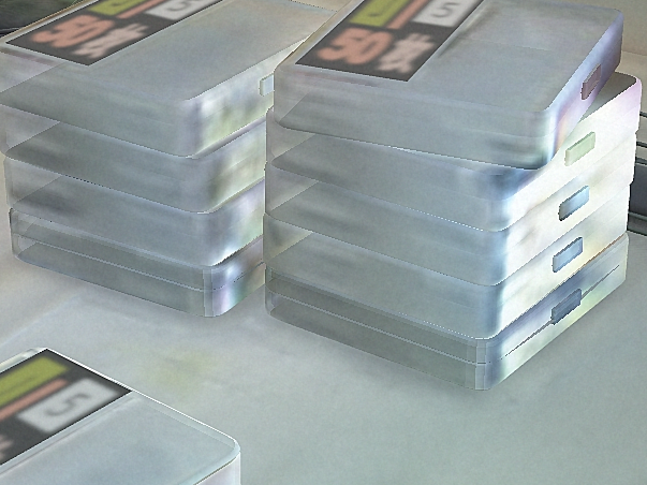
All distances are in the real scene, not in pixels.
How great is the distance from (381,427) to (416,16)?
0.108 m

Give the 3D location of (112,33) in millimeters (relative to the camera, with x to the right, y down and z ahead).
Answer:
(-57, -56, 533)

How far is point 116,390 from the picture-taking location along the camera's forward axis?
46.2cm

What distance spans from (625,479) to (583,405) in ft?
0.106

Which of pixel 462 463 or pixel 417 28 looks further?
pixel 417 28

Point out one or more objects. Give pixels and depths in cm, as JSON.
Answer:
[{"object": "translucent plastic box", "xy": [221, 180], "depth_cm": 50.6}]

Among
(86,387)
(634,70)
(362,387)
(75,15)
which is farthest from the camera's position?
(634,70)

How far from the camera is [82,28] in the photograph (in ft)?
1.760

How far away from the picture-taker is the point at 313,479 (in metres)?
0.460

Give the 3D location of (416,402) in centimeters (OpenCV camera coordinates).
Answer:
(2.3, 3.9, 48.9)

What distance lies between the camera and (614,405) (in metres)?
0.489

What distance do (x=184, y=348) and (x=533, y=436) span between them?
9.5 cm

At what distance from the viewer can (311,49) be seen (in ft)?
1.610

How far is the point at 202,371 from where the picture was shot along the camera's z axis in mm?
501

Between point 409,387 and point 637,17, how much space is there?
0.273 meters

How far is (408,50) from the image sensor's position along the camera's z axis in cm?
49.1

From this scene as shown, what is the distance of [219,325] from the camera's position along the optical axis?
52.1cm

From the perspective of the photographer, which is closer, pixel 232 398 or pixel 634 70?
pixel 232 398
